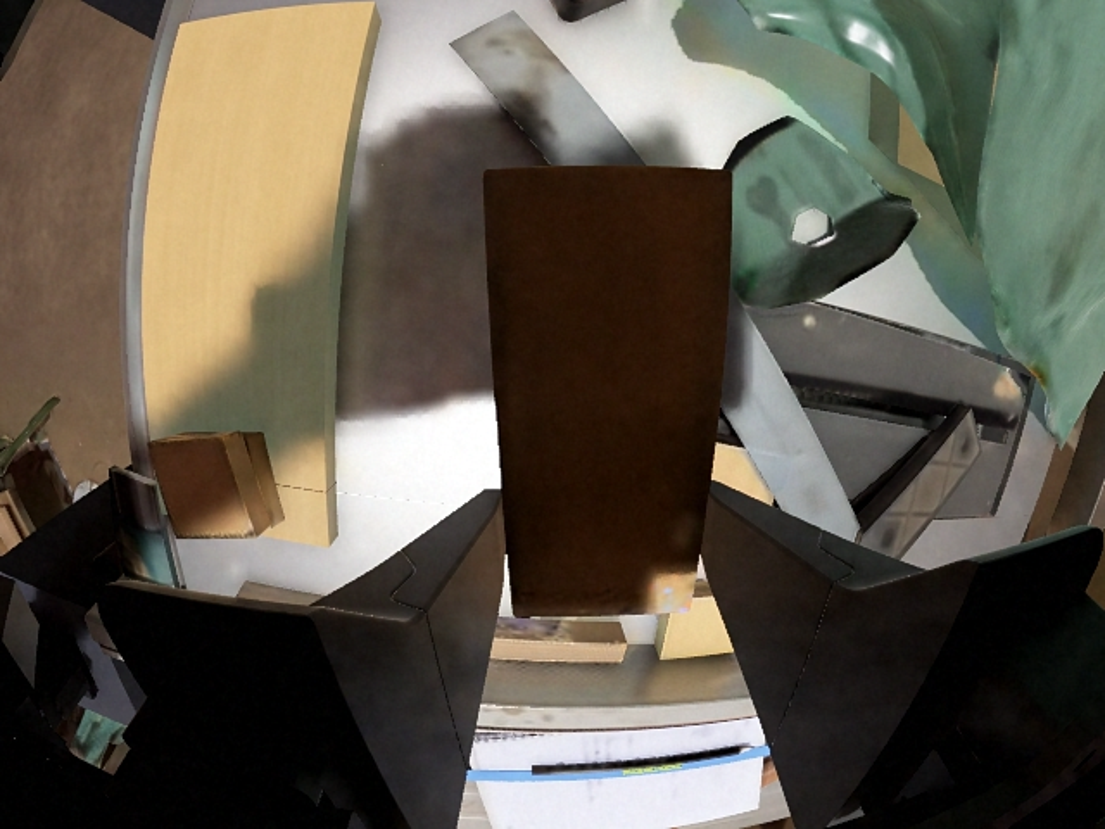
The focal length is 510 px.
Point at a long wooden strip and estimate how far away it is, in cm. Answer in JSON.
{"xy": [579, 636], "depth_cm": 25.1}
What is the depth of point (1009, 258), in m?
0.155
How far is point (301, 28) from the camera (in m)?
0.153
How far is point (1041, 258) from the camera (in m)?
0.143
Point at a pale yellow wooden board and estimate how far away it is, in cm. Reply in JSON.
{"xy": [221, 128], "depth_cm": 16.2}
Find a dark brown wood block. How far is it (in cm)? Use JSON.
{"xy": [591, 436], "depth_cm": 9.3}
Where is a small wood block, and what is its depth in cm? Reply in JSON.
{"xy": [195, 494], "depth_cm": 17.6}
